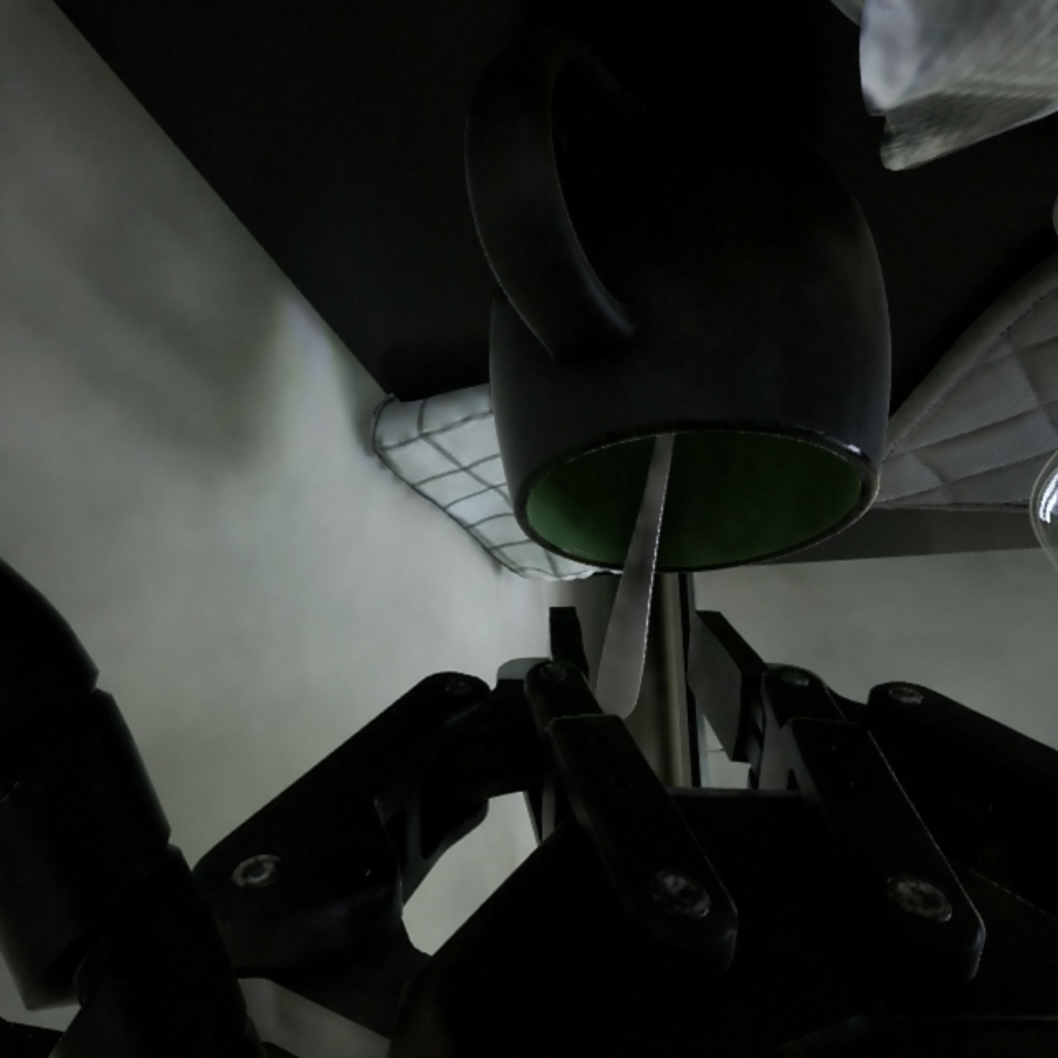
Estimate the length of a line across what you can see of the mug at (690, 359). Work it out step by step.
Actual size ≈ 12.5 cm
Opposite edges: (661, 104), (714, 570)
Size in the image = √((714 − 661)² + (570 − 104)²) = 469 px
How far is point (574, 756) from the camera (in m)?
0.087
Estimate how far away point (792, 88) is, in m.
0.165
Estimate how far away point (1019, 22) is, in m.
0.087
